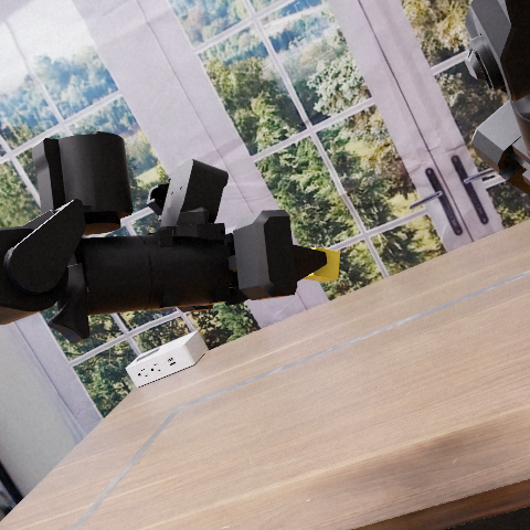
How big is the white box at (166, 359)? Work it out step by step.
Actual size ≈ 15.5 cm
Edges: (129, 375), (205, 343)
Size in pixels = √((205 − 129)² + (375 − 343)²) = 82 px
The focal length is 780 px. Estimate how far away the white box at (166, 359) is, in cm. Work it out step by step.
Distance = focal length × actual size / size in pixels = 780 × 15.5 / 82 = 147.4 cm
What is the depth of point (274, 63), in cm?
127.5
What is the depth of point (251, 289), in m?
0.559
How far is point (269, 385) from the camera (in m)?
1.110
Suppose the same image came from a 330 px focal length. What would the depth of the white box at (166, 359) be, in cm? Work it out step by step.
Distance = focal length × actual size / size in pixels = 330 × 15.5 / 82 = 62.4 cm
